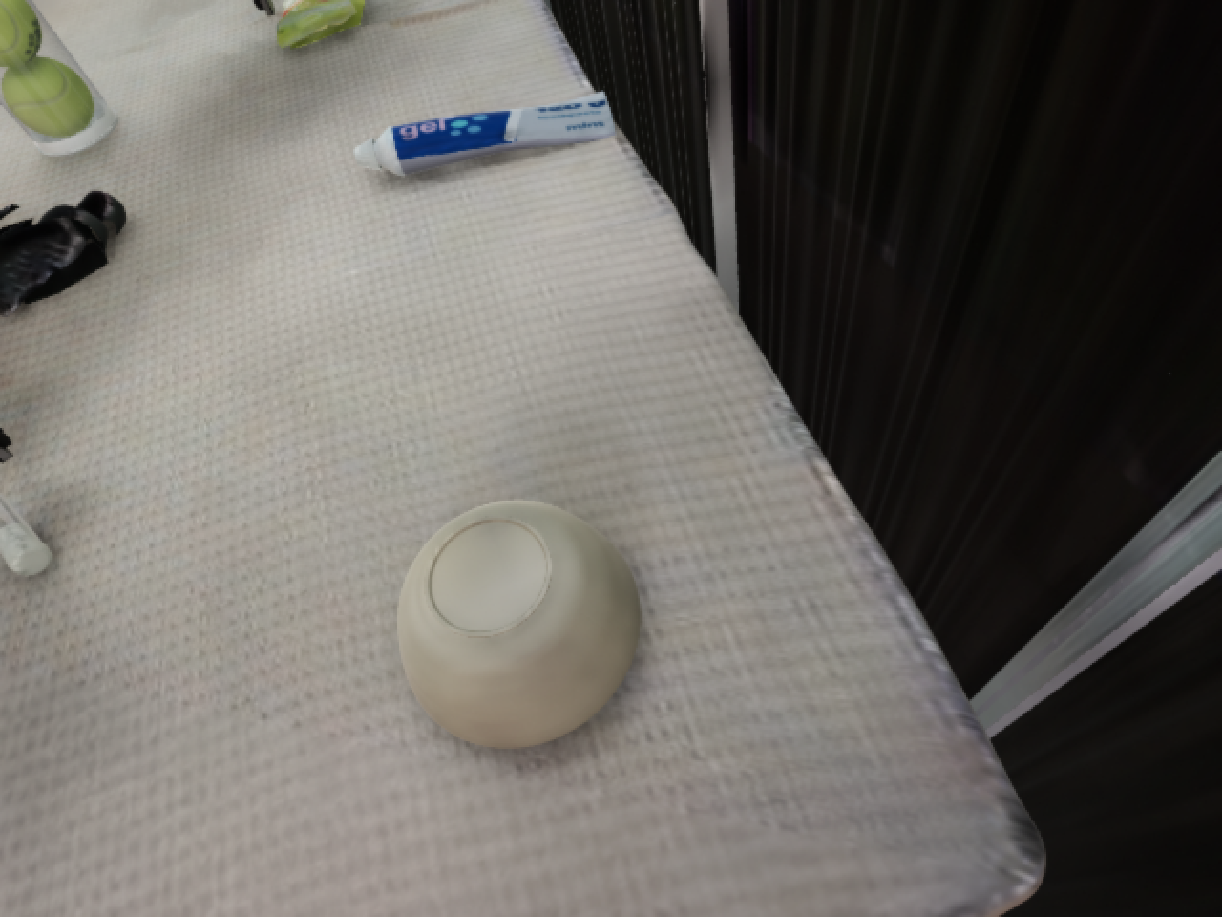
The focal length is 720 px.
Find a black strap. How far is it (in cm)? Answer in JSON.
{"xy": [23, 272], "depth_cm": 53.5}
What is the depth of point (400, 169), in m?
0.554
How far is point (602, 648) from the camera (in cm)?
31.4
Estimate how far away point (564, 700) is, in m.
0.308
